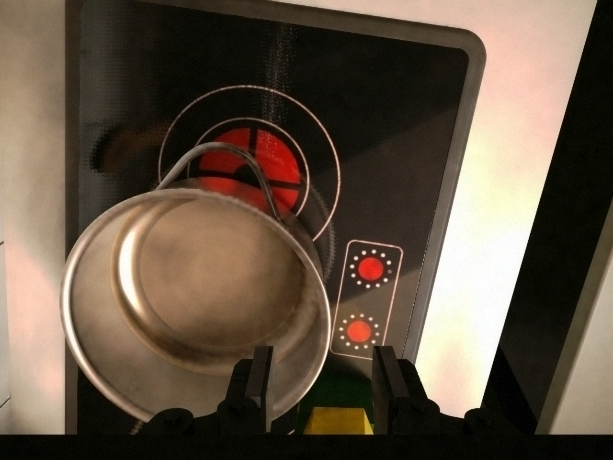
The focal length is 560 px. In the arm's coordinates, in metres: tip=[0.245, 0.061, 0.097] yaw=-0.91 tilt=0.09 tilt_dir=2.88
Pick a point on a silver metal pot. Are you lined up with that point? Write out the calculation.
Silver metal pot: at (250, 260)
Going straight down, the gripper lands at: (327, 325)
Gap right in the picture ≈ -0.042 m
Gap up in the picture ≈ 0.008 m
Picture right, in the arm's axes = (cos(yaw), sin(yaw)) = (cos(-0.91), sin(-0.91)) = (0.614, -0.790)
Picture up, in the arm's axes = (-sin(yaw), cos(yaw)) = (0.790, 0.614)
Move = gap right × picture right + gap up × picture up = -0.042 × (0.614, -0.790) + 0.008 × (0.790, 0.614) = (-0.019, 0.038) m
Target = tip + move = (0.245, 0.061) + (-0.019, 0.038) = (0.226, 0.099) m
Length of the move = √((-0.019)² + 0.038²) = 0.042 m
Lined up (within 0.02 m)? 0.042 ≥ 0.02, so no
